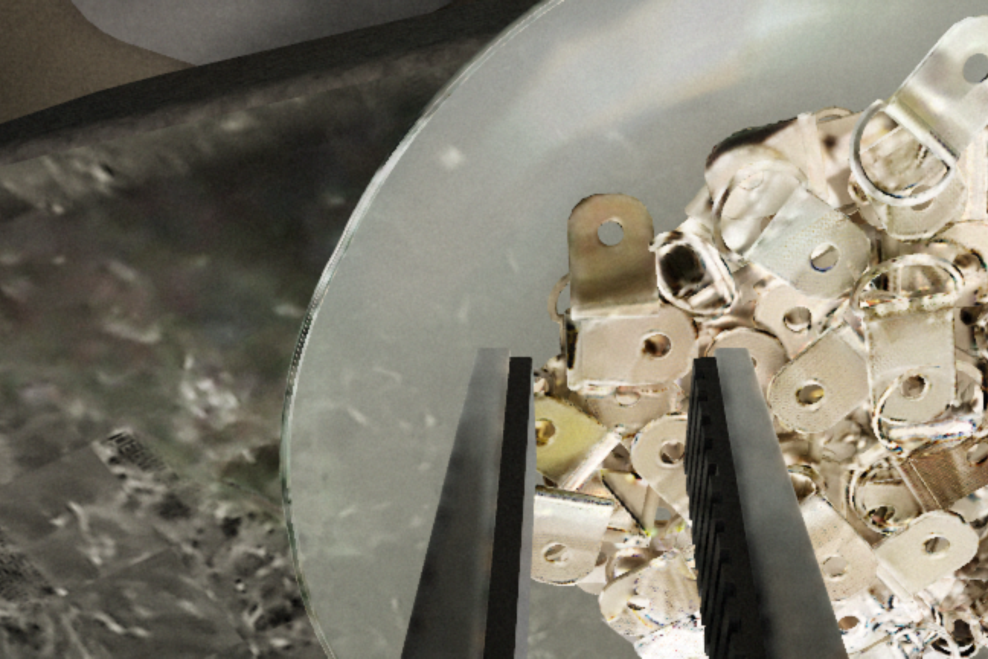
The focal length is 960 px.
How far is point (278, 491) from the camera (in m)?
0.189
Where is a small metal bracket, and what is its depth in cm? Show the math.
Pixel: (898, 554)
Edges: (879, 581), (967, 521)
Size in the image = √((967 - 879)² + (581 - 521)²) = 107 px
Actual size ≈ 1.9 cm
Distance = focal length × actual size / size in the image = 960 × 1.9 / 107 = 17.0 cm
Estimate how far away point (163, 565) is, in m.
0.194
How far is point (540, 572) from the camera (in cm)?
17.6
